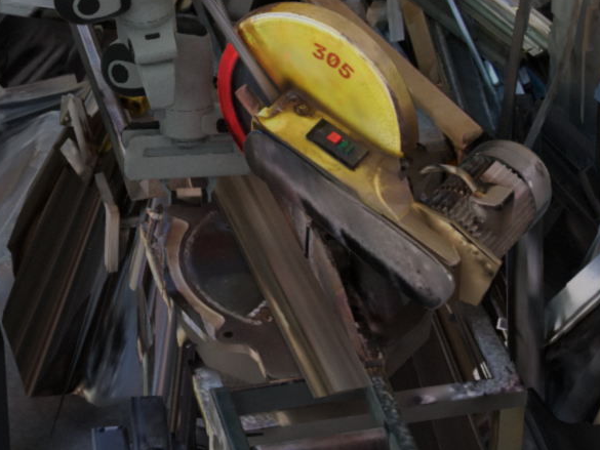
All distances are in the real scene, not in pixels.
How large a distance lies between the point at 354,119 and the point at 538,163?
0.947 ft

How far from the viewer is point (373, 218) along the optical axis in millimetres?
3911

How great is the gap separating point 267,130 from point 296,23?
6.44 inches

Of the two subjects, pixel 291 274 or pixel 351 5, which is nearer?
pixel 291 274

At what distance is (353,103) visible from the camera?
3980 millimetres

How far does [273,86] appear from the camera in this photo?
4078mm

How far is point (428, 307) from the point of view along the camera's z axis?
12.935 ft

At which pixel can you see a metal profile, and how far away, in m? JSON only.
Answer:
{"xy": [262, 216], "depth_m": 4.246}

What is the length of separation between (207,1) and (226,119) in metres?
0.236

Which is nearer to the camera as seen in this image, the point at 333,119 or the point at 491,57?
the point at 333,119

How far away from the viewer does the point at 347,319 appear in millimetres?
4031

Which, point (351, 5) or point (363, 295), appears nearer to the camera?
point (363, 295)

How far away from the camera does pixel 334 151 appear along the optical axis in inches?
155.69

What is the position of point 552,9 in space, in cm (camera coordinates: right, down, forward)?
(43.0, -36.7, 464.8)

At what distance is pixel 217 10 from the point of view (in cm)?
398.4

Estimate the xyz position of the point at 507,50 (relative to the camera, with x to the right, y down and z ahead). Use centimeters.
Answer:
(36.4, -30.7, 479.1)

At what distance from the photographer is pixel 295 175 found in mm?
3948

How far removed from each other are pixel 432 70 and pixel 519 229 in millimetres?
842

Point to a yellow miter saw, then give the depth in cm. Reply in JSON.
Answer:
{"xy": [278, 92], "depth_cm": 407.8}
